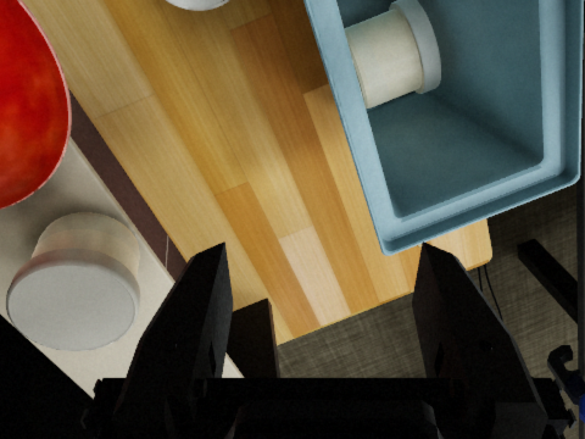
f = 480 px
- Are the camera and the surface at [310, 5] less than 400 mm apart? (Y/N)
- Y.
- How far is the surface at [535, 348] to the surface at [310, 5]? Tell me briefly.
- Looks like 1939 mm.
- Camera distance of the surface at [535, 348]? Answer in a sentence.
- That's 1789 mm.
- Which of these two is further from the camera: the surface at [55, 188], the surface at [380, 78]? Answer in a sentence.
- My answer is the surface at [380, 78].
- What's the as-the-crow-flies distance from the surface at [380, 78] to the surface at [55, 188]? Tell me briefly.
- Estimated: 179 mm.
- I want to know how far the surface at [418, 412] is from the camera. Answer in a sentence.
- I'd say 68 mm.
